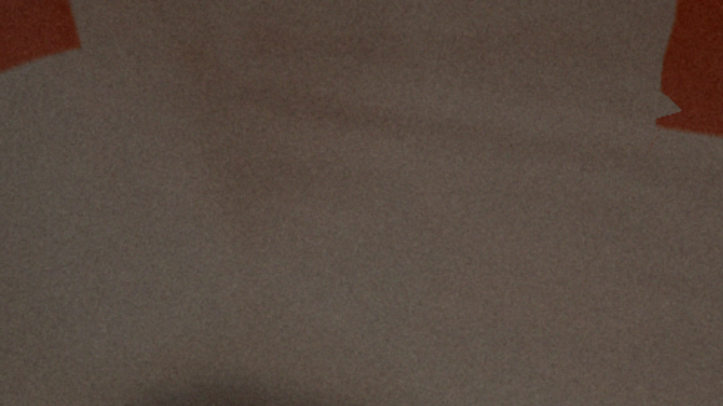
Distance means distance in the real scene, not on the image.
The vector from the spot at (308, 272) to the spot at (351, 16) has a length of 87 millimetres.
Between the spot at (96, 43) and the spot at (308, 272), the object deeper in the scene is the spot at (308, 272).
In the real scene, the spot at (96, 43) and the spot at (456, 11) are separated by 92 millimetres, point to point.
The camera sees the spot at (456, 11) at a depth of 202 millimetres.
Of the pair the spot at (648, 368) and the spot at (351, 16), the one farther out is the spot at (648, 368).
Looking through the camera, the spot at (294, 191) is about 255 millimetres away.
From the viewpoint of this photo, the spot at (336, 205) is 253 millimetres away.
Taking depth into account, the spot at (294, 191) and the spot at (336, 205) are 12 millimetres apart.
